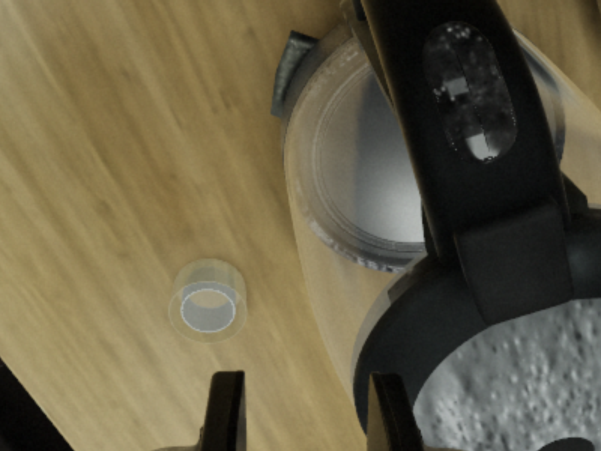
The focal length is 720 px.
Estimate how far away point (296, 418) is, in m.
0.554
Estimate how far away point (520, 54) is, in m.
0.183
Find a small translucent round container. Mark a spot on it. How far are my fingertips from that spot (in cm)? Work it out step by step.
Where the fingertips would meet: pixel (307, 407), depth ≈ 16.6 cm
Small translucent round container: pixel (221, 307), depth ≈ 48.7 cm
Ahead = object depth - fingertip depth = 48.7 - 16.6 = 32.1 cm
Right of the fingertips ≈ -5.1 cm
Down from the fingertips ≈ -0.7 cm
Straight-line distance = √(ahead² + right² + down²) = √(32.1² + (-5.1)² + (-0.7)²) = 32.5 cm
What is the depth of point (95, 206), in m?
0.444
